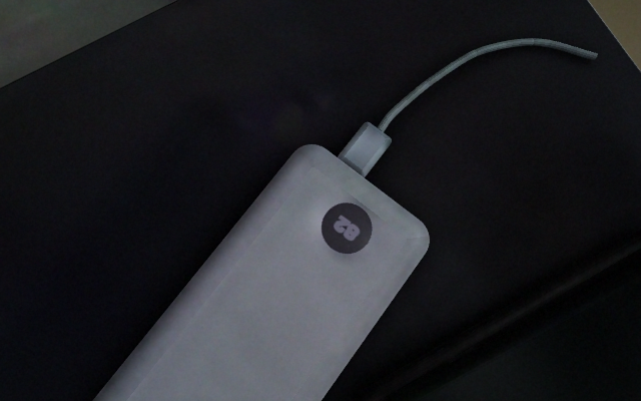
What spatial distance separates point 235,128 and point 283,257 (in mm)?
72

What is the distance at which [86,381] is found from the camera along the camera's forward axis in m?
0.150

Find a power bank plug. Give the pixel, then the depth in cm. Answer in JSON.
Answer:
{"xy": [365, 147], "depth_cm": 14.9}

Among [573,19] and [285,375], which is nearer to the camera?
[285,375]

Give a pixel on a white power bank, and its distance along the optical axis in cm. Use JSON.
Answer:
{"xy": [288, 296], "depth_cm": 12.8}

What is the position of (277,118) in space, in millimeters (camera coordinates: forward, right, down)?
(169, -20, -39)

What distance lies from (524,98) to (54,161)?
0.742 ft

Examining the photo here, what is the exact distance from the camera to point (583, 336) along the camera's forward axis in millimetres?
140

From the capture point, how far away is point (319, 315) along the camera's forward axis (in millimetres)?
127

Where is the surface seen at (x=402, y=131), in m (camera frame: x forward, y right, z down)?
(0.171, 0.040, -0.033)

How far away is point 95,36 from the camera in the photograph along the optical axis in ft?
0.828

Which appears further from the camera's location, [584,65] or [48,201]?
[584,65]

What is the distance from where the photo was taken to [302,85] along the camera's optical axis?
0.566 ft

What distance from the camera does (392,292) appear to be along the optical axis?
133mm

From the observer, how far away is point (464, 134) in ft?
0.567

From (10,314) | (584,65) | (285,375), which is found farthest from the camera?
(584,65)

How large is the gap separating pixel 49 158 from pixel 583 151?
0.832ft

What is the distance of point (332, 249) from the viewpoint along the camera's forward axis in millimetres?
131

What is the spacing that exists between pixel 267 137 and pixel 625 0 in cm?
134.8
